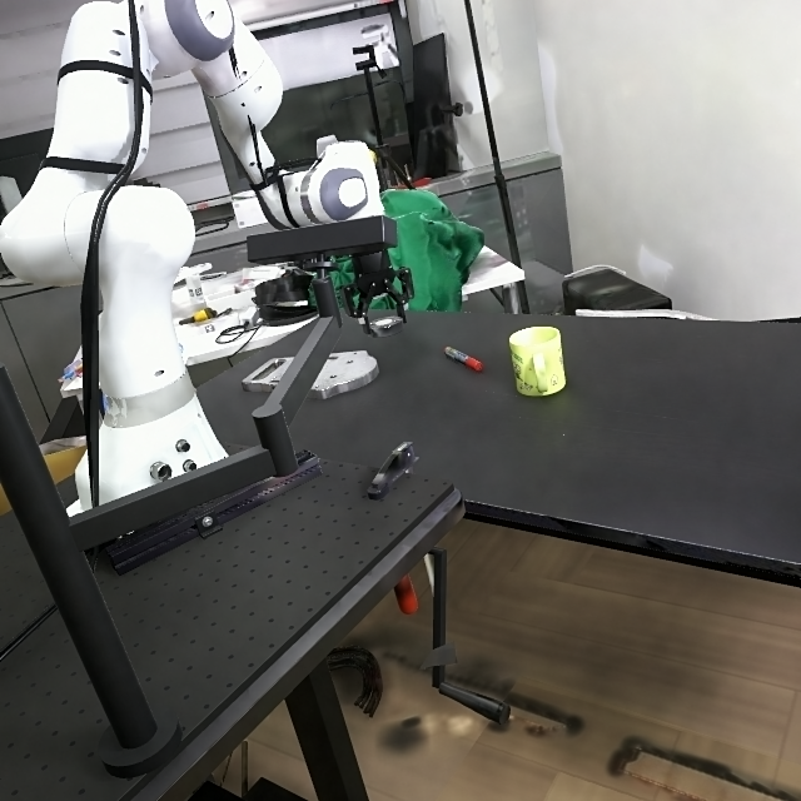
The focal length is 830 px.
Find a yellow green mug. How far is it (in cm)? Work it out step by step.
Pixel: (545, 354)
Opposite edges: (513, 365), (561, 357)
Apparent size = √((561 − 513)² + (365 − 357)²) = 49 px
True size ≈ 8.3 cm
Depth = focal length × true size / apparent size = 830 × 8.3 / 49 = 140.6 cm
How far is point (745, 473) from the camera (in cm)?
108.5
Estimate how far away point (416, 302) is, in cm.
211.9
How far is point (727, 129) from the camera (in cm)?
218.1
